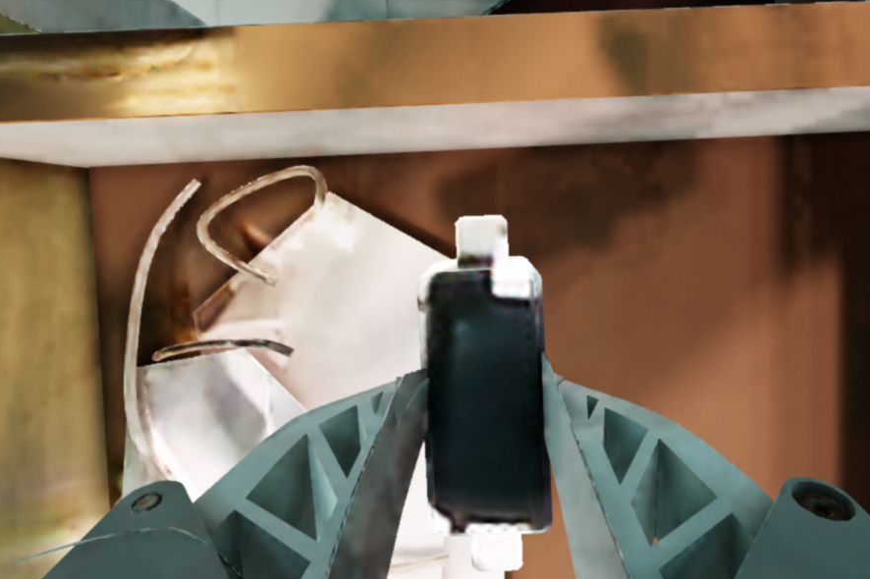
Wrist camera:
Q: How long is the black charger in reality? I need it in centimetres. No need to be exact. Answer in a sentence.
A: I'd say 8 centimetres.
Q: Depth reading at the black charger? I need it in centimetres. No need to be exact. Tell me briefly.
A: About 11 centimetres from the camera.
